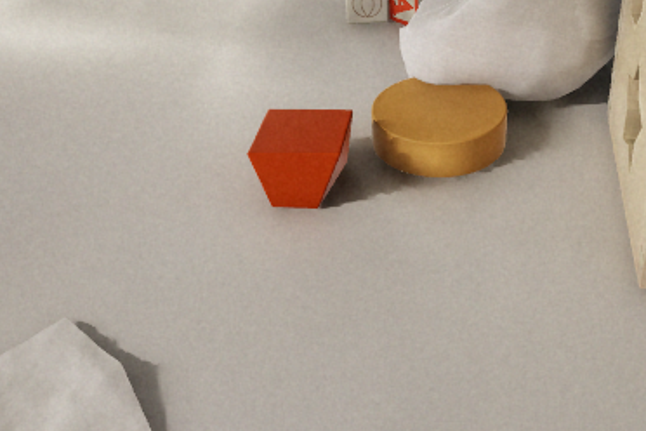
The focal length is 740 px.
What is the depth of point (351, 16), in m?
0.525
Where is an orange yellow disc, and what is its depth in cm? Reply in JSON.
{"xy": [435, 119], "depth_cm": 37.0}
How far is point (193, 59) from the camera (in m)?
0.479
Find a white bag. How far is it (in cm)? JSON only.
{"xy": [551, 14], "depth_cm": 37.6}
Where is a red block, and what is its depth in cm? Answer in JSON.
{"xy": [309, 152], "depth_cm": 32.5}
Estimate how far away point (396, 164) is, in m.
0.366
